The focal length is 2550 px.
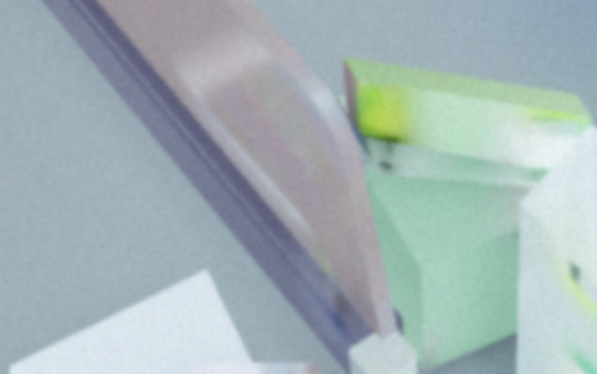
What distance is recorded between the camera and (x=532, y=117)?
159.0cm

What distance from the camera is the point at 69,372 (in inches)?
62.11

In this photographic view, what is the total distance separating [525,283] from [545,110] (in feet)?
0.36

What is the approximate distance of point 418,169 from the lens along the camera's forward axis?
1631mm

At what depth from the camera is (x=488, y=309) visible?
1.70 m

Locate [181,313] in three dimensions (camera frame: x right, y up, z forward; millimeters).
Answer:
(-74, -79, 1598)

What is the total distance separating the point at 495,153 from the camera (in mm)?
1626

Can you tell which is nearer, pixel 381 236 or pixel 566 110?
pixel 566 110

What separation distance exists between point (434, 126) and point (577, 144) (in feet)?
0.45

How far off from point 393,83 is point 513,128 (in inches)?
3.23

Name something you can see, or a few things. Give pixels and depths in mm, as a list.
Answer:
- green box [390,112]: 1616 mm

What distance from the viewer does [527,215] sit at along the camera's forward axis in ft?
4.93

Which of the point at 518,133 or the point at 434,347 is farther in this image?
the point at 434,347

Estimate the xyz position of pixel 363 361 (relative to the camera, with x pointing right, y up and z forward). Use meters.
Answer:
(0.040, -0.108, 1.573)

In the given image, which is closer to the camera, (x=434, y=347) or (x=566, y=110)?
(x=566, y=110)

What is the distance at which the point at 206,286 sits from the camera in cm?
160.9

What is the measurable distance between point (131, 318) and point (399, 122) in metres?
0.21

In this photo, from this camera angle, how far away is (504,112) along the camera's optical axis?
1.59 metres
